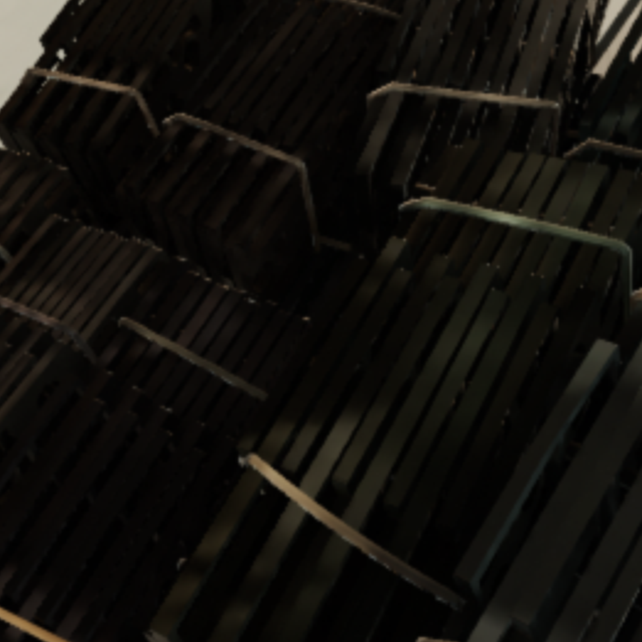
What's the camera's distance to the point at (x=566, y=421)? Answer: ~6.6in.
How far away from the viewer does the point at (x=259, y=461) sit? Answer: ~7.1in.
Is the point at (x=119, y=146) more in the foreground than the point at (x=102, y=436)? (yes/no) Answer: No.
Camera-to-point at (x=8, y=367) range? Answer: ~10.2in.
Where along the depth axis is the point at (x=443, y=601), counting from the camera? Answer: ~6.3in.
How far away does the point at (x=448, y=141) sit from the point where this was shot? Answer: ~10.9in.
